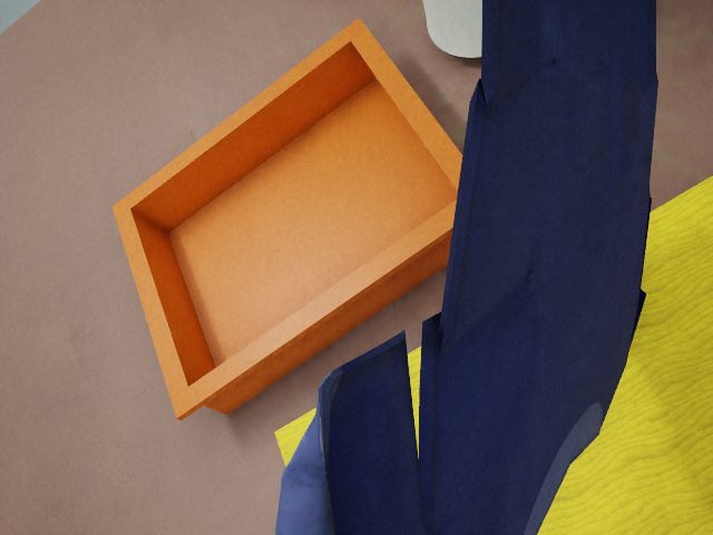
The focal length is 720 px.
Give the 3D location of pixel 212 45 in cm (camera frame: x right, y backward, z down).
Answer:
(-20.0, -99.8, -30.7)

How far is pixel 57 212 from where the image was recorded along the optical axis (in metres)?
1.001

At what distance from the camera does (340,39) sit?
0.784 m

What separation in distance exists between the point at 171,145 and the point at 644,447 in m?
0.699

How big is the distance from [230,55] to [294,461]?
0.892 metres

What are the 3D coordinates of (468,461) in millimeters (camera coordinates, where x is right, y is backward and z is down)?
(37, -236, 64)

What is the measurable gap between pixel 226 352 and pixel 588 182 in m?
0.538

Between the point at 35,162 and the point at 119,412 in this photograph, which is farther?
the point at 35,162

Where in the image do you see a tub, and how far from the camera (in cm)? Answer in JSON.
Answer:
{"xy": [213, 261], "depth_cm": 82.8}

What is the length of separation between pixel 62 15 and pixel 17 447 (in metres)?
0.734

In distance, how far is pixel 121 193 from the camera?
956 mm

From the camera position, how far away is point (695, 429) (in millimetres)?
475

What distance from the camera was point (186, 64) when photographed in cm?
100.6

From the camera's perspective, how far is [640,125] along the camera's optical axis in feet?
1.262

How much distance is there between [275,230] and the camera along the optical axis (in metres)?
0.806

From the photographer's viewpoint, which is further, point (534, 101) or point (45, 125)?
point (45, 125)

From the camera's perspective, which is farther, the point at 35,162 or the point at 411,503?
the point at 35,162

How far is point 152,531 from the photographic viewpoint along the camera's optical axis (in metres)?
0.725
